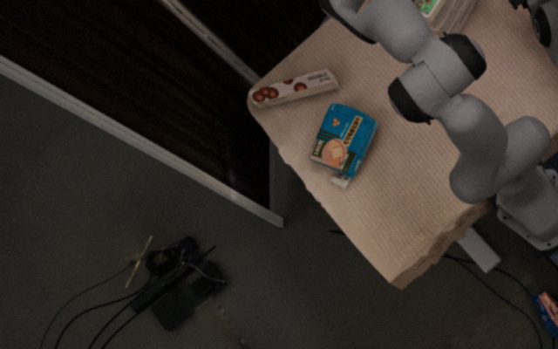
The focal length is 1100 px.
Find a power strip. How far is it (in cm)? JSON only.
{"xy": [136, 306], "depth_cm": 400.9}
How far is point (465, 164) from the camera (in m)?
2.449
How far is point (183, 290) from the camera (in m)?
3.938
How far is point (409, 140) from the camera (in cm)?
300.1
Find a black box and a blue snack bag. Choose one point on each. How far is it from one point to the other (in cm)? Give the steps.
Black box: at (199, 291), depth ~ 391.2 cm
Blue snack bag: at (347, 141), depth ~ 301.8 cm
Gap in the image plane ~ 69.5 cm
Depth gap = 391.2 - 301.8 = 89.4 cm
Total distance = sqrt(gap in the image plane**2 + depth gap**2) = sqrt(69.5**2 + 89.4**2) = 113.2 cm
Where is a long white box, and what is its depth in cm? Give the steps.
Position in the image: (301, 82)
Opposite edges: (252, 99), (334, 77)
Size in pixels = sqrt((334 - 252)**2 + (99 - 77)**2) = 85 px
Physical size ~ 25.5 cm
Distance from the camera = focal length * physical size / size in pixels = 1100 * 25.5 / 85 = 330.0 cm
